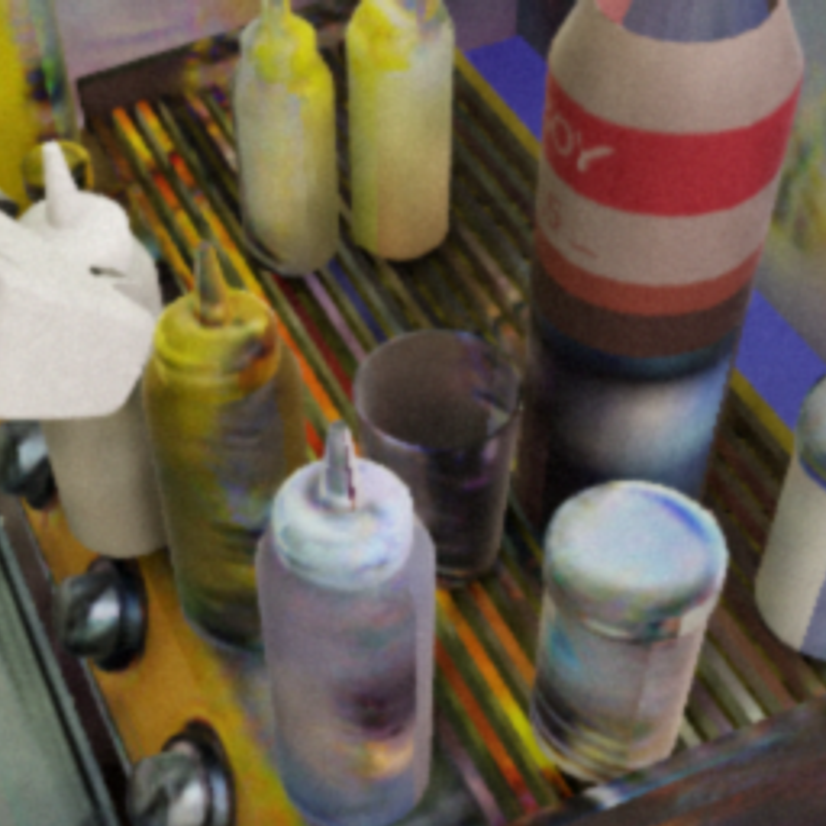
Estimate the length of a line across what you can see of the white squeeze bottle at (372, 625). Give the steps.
Physical span ≈ 6.2 cm
Opposite edges: (262, 625), (435, 625)
Span in the image = 435 - 262 = 173 px
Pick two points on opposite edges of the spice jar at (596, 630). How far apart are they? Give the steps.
Physical span ≈ 5.9 cm
Opposite edges: (538, 625), (702, 639)
Span in the image = √((702 - 538)² + (639 - 625)²) = 165 px
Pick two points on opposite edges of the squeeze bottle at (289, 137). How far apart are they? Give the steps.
Physical span ≈ 5.1 cm
Opposite edges: (232, 140), (335, 136)
Span in the image = √((335 - 232)² + (140 - 136)²) = 103 px
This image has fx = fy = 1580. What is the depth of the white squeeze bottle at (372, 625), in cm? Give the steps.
Depth = focal length · physical span / span in the image = 1580 · 6.2 / 173 = 56.6 cm
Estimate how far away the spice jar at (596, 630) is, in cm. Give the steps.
Depth = focal length · physical span / span in the image = 1580 · 5.9 / 165 = 56.5 cm
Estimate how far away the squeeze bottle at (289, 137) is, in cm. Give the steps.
Depth = focal length · physical span / span in the image = 1580 · 5.1 / 103 = 78.2 cm
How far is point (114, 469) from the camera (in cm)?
70.4
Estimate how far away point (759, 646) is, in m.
0.694
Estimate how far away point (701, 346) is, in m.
0.609
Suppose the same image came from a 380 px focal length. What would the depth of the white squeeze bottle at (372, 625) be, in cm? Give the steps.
Depth = focal length · physical span / span in the image = 380 · 6.2 / 173 = 13.6 cm
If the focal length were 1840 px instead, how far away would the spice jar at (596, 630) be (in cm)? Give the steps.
Depth = focal length · physical span / span in the image = 1840 · 5.9 / 165 = 65.8 cm
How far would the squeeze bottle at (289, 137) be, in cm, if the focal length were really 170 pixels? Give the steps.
Depth = focal length · physical span / span in the image = 170 · 5.1 / 103 = 8.4 cm
